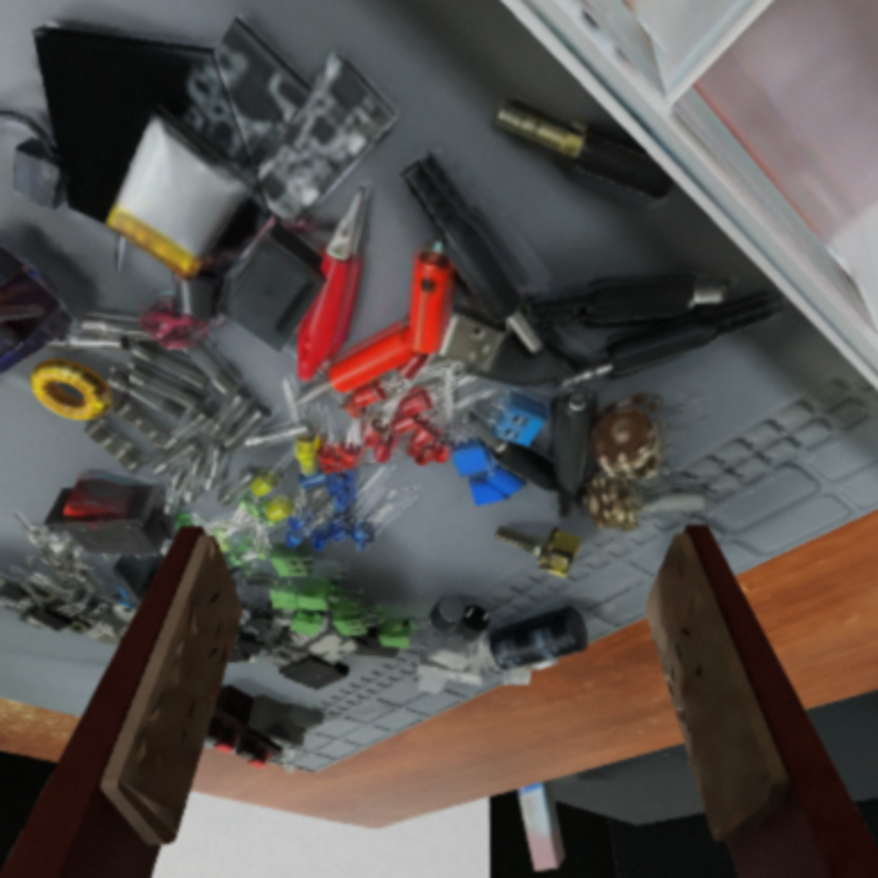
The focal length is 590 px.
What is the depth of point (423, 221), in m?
0.13
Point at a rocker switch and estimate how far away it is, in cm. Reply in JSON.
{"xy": [130, 520], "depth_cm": 18.7}
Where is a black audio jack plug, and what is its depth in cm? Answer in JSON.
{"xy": [625, 166], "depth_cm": 11.4}
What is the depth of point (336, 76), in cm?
10.8
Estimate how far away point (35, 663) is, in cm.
30.0
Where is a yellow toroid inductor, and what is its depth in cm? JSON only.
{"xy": [51, 375], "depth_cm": 15.5}
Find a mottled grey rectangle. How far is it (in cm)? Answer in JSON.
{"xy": [355, 123], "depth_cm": 11.4}
